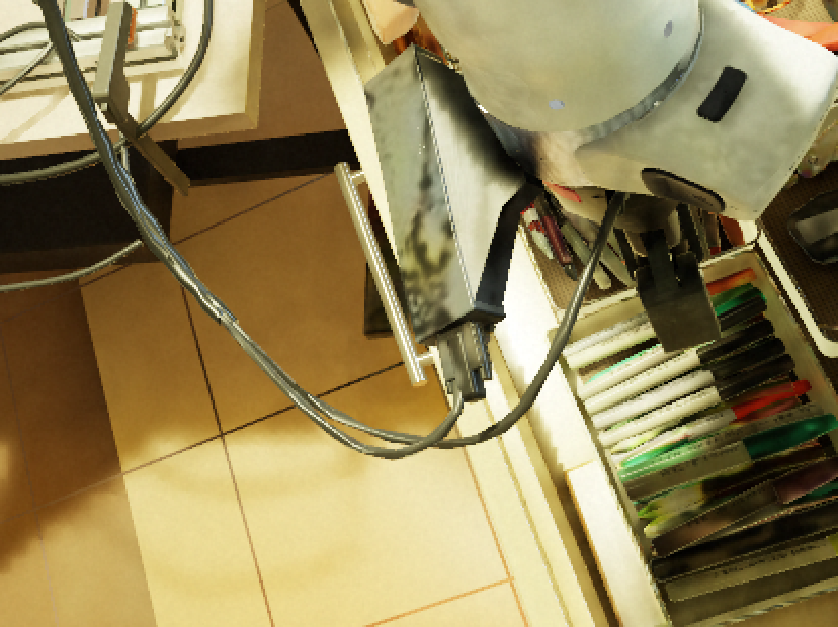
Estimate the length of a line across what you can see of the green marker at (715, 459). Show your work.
Actual size ≈ 13.7 cm
Edges: (625, 490), (835, 420)
Size in the image = √((835 - 625)² + (490 - 420)²) = 221 px
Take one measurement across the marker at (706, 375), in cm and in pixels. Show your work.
Actual size ≈ 13.5 cm
Edges: (593, 424), (783, 343)
Size in the image = √((783 - 593)² + (424 - 343)²) = 207 px
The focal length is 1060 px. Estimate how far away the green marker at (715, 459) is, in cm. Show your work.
Distance from the camera = focal length × actual size / size in the image = 1060 × 13.7 / 221 = 65.7 cm
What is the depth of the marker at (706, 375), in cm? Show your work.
Distance from the camera = focal length × actual size / size in the image = 1060 × 13.5 / 207 = 69.1 cm
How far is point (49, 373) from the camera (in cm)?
185.6
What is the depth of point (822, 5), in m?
0.797
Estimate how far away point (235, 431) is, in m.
1.695
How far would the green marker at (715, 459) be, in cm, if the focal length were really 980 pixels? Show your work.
Distance from the camera = focal length × actual size / size in the image = 980 × 13.7 / 221 = 60.8 cm
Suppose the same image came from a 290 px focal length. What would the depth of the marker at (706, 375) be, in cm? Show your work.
Distance from the camera = focal length × actual size / size in the image = 290 × 13.5 / 207 = 18.9 cm
